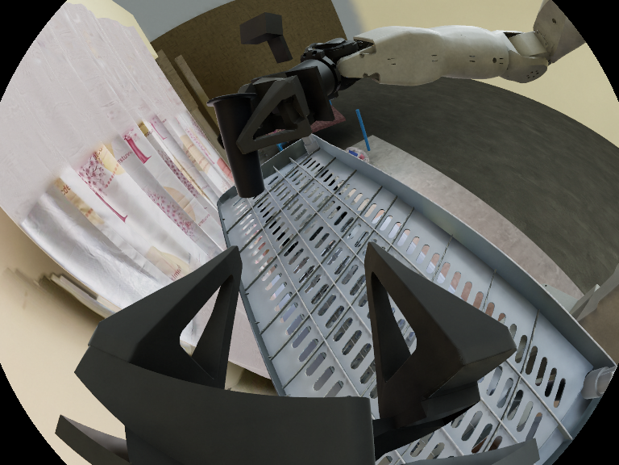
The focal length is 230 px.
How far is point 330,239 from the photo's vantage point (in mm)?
313

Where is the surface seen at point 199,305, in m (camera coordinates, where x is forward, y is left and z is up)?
(0.070, 0.037, -0.025)

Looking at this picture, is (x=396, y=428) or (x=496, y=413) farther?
(x=496, y=413)

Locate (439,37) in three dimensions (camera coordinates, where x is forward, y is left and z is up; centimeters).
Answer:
(21.3, -19.0, 28.4)

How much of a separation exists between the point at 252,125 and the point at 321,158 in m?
0.293

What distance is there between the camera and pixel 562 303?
0.505m

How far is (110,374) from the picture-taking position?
31 mm

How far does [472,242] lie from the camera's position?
0.702 ft

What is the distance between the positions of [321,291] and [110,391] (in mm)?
532

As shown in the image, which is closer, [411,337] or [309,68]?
[309,68]

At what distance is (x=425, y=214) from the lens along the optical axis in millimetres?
281

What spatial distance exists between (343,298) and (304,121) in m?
0.192

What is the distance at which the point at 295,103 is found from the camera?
0.670ft

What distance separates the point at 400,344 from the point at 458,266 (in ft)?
0.620

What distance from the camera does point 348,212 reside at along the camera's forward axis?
336 millimetres

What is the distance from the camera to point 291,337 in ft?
0.756
